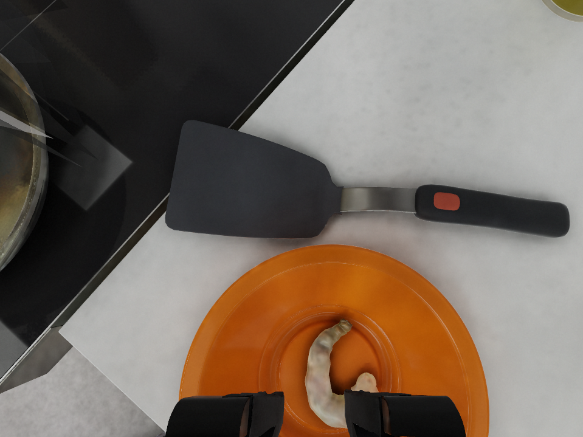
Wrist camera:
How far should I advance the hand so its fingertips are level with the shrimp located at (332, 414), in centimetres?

3.5 cm

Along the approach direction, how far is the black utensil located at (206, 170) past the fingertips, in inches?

1.0 in

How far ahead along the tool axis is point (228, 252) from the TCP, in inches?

2.2 in

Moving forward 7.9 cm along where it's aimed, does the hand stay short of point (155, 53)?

No

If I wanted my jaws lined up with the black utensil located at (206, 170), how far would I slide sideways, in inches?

Left by 2.8 in

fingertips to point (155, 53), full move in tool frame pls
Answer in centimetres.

Left by 13.1 cm; up by 24.2 cm; forward by 5.8 cm

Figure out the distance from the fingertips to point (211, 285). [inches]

4.2 in

